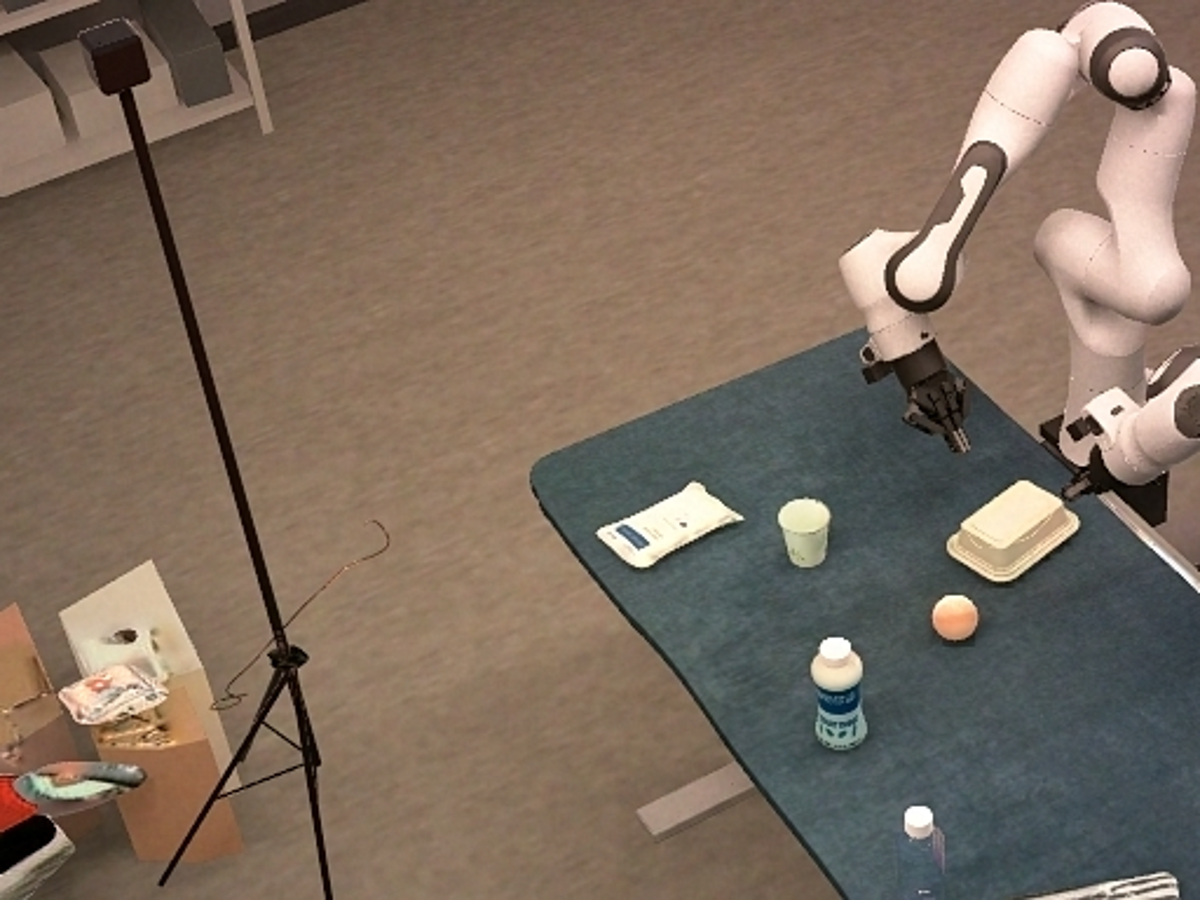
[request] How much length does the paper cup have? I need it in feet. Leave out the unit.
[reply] 0.3
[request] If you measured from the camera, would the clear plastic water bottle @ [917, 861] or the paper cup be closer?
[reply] clear plastic water bottle
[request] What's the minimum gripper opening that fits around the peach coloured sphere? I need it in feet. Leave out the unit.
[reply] 0.2
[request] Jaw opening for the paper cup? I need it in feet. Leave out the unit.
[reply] 0.2
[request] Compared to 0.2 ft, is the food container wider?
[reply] yes
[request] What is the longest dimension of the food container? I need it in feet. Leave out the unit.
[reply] 0.6
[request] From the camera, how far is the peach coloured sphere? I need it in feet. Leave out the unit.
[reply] 10.7
